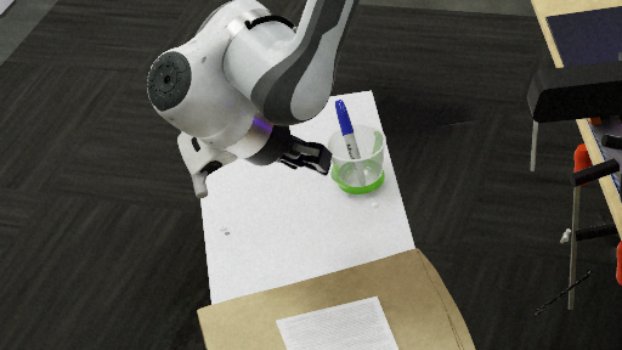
Q: What's the distance to the spot at pixel (x=152, y=309) from the camera position?
A: 294 cm from the camera.
Q: Can you tell how far the marker at (x=351, y=137) is from the camera?
A: I'd say 210 cm.
Q: what is the distance from camera to the spot at pixel (x=436, y=125) minus the distance to the spot at pixel (x=218, y=167)
A: 152 cm behind.
Q: Range to the spot at pixel (x=496, y=207)?
A: About 304 cm.
Q: Camera distance of the spot at pixel (x=196, y=295)?
A: 295 cm or so.
Q: Estimate the distance between the camera and the spot at pixel (x=374, y=57).
A: The spot at pixel (x=374, y=57) sits about 357 cm away.
Q: How far into the scene is the spot at pixel (x=233, y=119), counting from the camera?
A: Depth: 170 cm.
